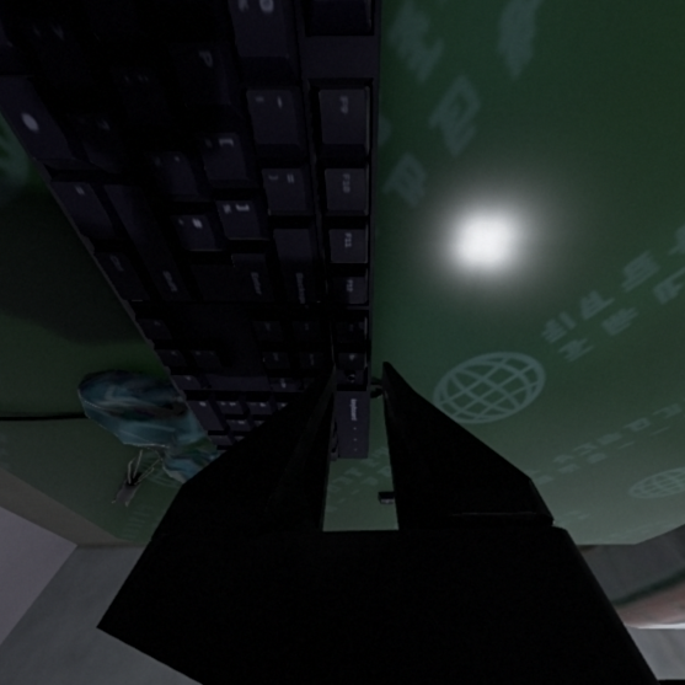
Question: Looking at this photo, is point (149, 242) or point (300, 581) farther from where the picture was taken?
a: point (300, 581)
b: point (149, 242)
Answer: b

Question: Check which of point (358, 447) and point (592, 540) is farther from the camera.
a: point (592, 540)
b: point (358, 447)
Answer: a

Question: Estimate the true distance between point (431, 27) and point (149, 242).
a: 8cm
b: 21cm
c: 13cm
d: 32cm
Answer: c

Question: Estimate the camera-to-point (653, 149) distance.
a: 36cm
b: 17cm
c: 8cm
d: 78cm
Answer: c

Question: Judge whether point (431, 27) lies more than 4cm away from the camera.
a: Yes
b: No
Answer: a

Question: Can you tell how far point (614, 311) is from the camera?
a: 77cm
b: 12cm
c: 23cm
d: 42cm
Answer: b

